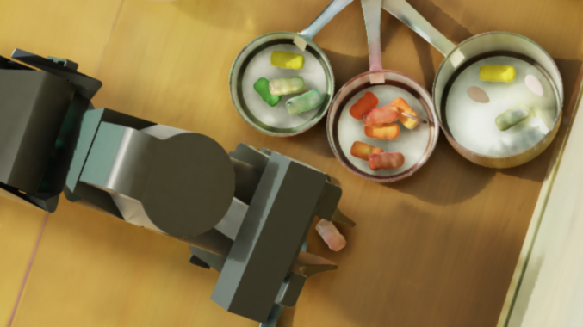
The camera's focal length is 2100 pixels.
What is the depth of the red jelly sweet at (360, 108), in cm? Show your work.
True span: about 2.0 cm
Edges: (352, 116), (375, 95)
Apparent span = sqrt((375 - 352)^2 + (116 - 95)^2) = 31 px
Distance = focal length * true span / apparent span = 2100 * 2.0 / 31 = 135.5 cm
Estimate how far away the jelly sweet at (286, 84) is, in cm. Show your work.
True span: about 2.4 cm
Edges: (268, 88), (304, 82)
Apparent span = sqrt((304 - 268)^2 + (88 - 82)^2) = 36 px
Distance = focal length * true span / apparent span = 2100 * 2.4 / 36 = 140.0 cm
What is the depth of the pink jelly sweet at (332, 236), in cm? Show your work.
True span: about 2.3 cm
Edges: (320, 220), (341, 248)
Apparent span = sqrt((341 - 320)^2 + (248 - 220)^2) = 35 px
Distance = focal length * true span / apparent span = 2100 * 2.3 / 35 = 138.0 cm
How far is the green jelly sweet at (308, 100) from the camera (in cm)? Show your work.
True span: about 2.4 cm
Edges: (287, 109), (321, 95)
Apparent span = sqrt((321 - 287)^2 + (109 - 95)^2) = 37 px
Distance = focal length * true span / apparent span = 2100 * 2.4 / 37 = 136.2 cm
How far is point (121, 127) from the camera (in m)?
1.13
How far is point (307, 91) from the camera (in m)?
1.37
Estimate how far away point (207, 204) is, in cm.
113.9
